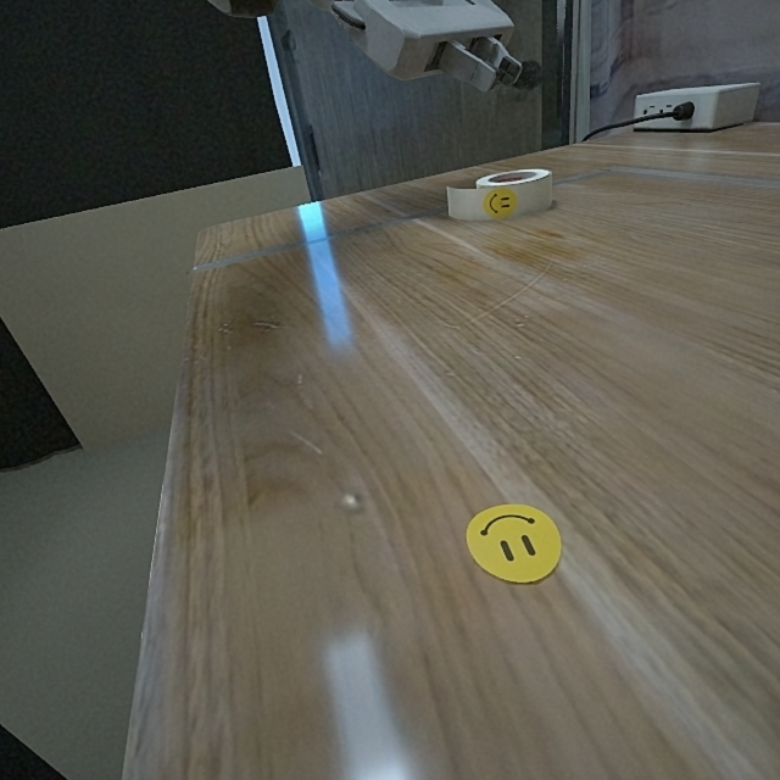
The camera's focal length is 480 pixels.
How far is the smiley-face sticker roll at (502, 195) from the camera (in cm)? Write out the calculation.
True size ≈ 9.3 cm
Edges: (448, 203), (551, 188)
Size in the image = √((551 − 448)² + (203 − 188)²) = 104 px
Depth = focal length × true size ÷ size in the image = 480 × 9.3 ÷ 104 = 42.9 cm
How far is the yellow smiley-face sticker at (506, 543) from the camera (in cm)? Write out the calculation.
True size ≈ 2.5 cm
Edges: (468, 543), (560, 543)
Size in the image = 560 − 468 = 92 px
Depth = focal length × true size ÷ size in the image = 480 × 2.5 ÷ 92 = 13.0 cm
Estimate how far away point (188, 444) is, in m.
0.201
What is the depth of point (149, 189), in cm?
155.4
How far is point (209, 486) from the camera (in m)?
0.175
